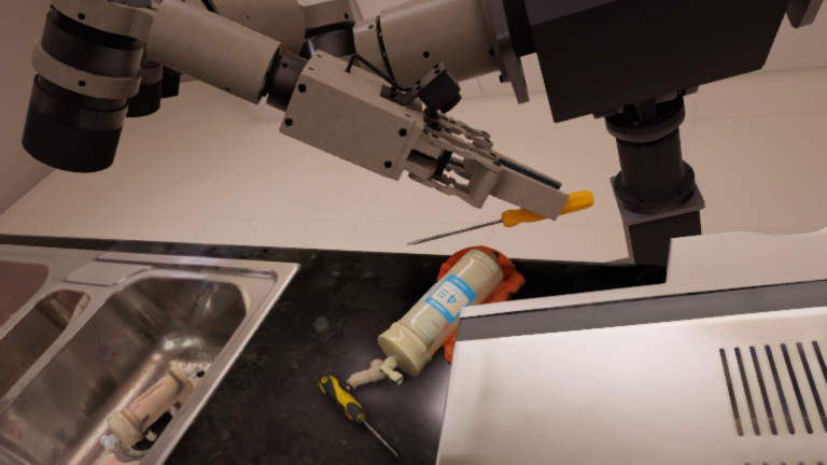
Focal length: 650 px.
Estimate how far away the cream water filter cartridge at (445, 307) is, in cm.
82.8
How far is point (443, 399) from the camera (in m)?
0.73
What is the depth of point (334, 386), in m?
0.77
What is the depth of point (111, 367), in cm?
114.5
